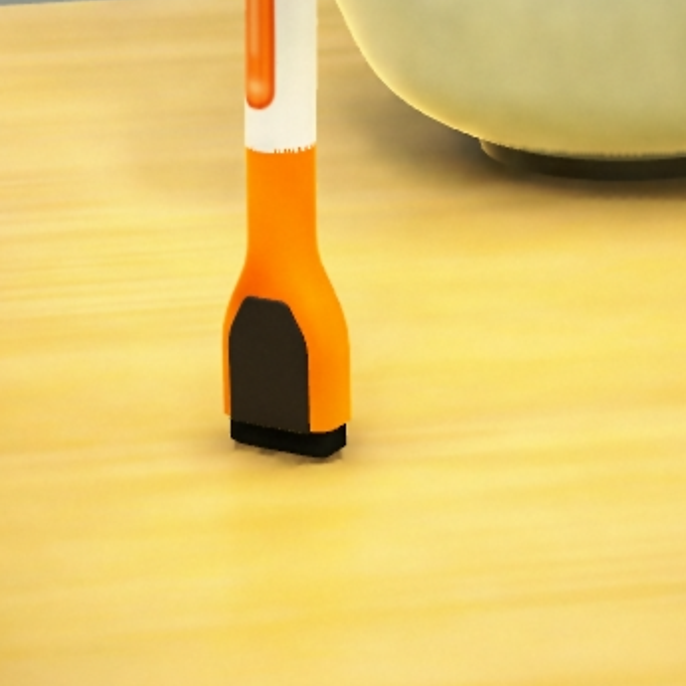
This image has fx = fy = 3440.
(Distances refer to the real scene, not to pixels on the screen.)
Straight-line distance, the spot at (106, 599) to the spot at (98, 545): 0.019 meters.
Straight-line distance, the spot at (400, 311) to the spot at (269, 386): 0.074 meters.
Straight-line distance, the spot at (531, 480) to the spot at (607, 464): 0.013 meters.
